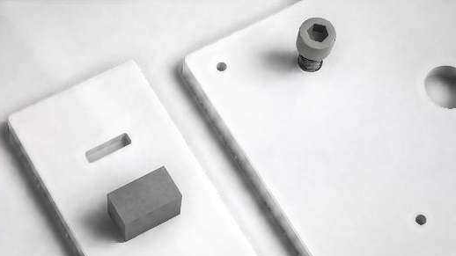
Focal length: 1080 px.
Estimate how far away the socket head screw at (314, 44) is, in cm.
37.9
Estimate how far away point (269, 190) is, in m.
0.367
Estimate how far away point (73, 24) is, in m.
0.398
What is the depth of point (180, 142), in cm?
37.2
